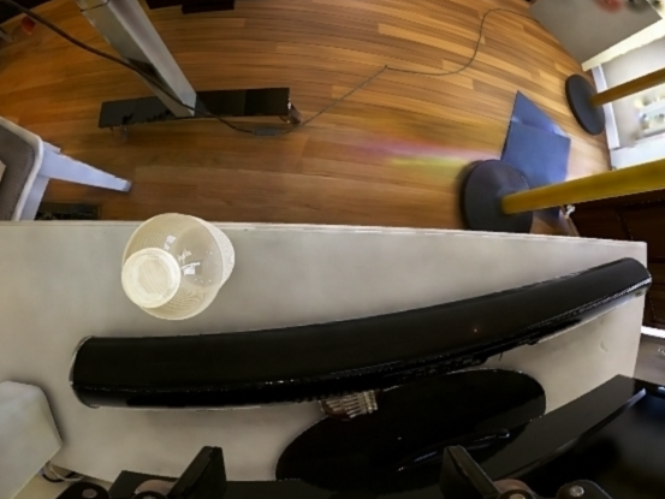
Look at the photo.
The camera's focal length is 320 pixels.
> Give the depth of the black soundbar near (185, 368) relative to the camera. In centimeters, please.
About 23.8 centimetres
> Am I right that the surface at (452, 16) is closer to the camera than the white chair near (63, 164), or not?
No
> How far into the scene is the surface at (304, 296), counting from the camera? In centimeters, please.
About 32.9 centimetres
